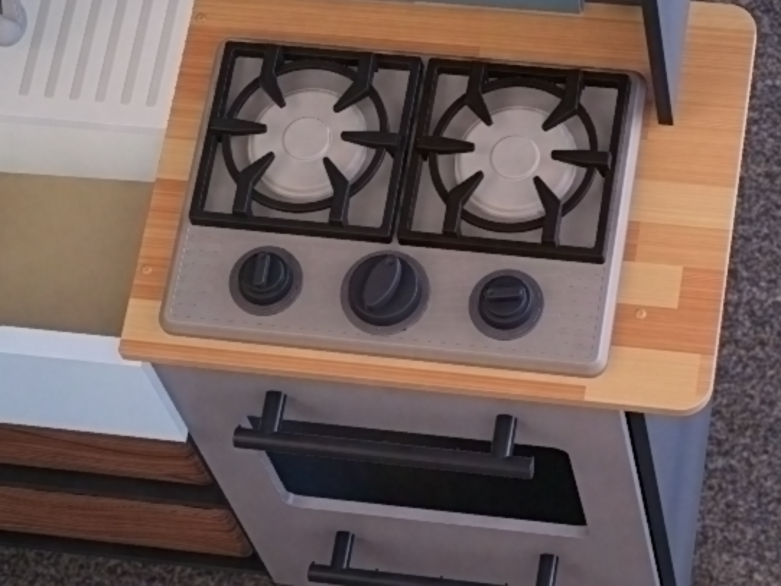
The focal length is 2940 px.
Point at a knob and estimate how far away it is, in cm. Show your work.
Pixel: (501, 300)
Opposite edges: (478, 303), (533, 303)
Span in the image = 533 − 478 = 55 px
Actual span ≈ 3.6 cm
Depth = focal length × actual span / span in the image = 2940 × 3.6 / 55 = 192.4 cm
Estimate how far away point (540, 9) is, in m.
1.937
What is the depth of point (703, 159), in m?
1.931
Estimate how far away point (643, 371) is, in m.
1.870
